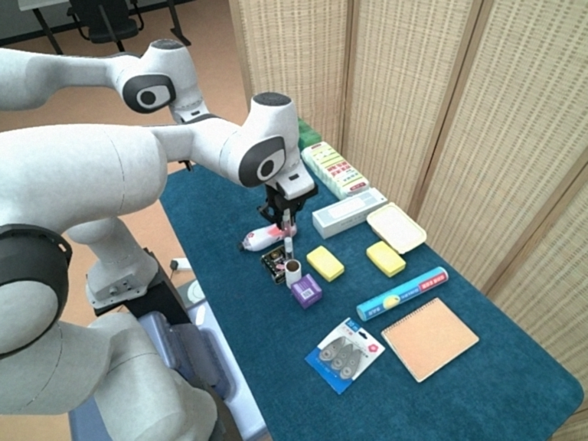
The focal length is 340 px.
* **measured depth of the white long box at pixel (365, 204):** 118 cm.
* **measured depth of the surface at (16, 212):** 30 cm.
* **measured depth of the blue cylinder at pixel (419, 288):** 98 cm.
